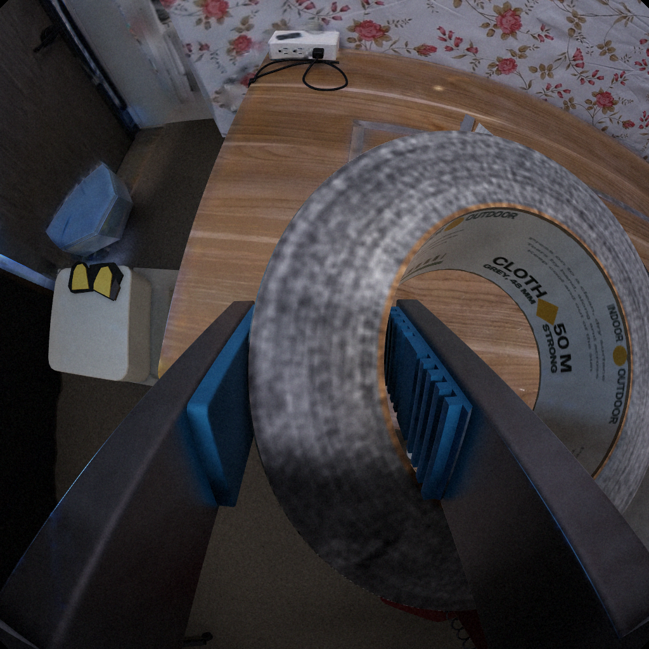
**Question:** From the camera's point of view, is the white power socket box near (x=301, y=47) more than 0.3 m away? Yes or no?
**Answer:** Yes

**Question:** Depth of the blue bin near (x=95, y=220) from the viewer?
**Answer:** Around 0.909 m

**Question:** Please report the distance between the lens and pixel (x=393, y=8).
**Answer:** Around 0.375 m

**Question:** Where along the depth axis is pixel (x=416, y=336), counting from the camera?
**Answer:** Around 0.060 m

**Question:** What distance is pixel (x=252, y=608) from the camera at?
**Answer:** Around 1.008 m

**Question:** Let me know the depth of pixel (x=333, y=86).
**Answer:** Around 0.465 m

